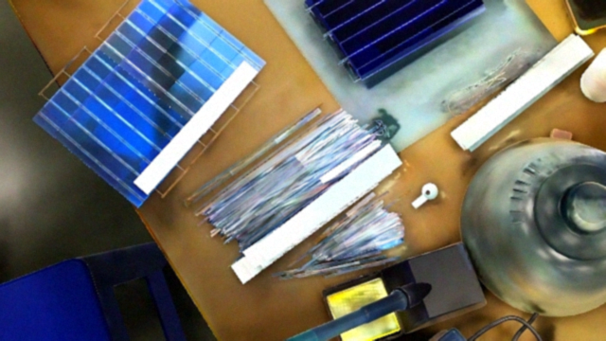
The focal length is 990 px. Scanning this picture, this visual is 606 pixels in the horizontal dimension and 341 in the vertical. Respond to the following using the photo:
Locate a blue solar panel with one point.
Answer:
(124, 107)

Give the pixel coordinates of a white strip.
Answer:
[338, 200]

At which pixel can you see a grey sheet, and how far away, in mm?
[476, 43], 1127 mm

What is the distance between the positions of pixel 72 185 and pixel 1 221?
0.146m

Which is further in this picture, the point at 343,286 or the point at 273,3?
the point at 273,3

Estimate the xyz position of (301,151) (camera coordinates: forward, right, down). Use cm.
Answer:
(109.8, -0.2, -2.1)

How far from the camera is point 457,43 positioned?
1127 millimetres

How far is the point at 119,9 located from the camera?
3.749 ft

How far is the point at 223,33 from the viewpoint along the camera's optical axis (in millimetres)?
1134

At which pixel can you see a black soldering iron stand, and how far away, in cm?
(453, 283), 102.4 cm

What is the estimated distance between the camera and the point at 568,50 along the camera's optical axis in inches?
43.62

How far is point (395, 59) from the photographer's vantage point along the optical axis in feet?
3.586

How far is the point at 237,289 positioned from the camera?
1068 millimetres

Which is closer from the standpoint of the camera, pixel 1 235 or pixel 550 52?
pixel 550 52

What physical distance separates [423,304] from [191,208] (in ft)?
0.899

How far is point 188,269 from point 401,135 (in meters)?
0.275

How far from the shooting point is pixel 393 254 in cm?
107.4

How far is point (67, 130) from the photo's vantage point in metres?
1.110

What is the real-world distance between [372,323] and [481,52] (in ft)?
1.085

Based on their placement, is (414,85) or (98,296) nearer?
(414,85)

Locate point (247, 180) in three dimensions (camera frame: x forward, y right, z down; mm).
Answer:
(1092, -61, 11)
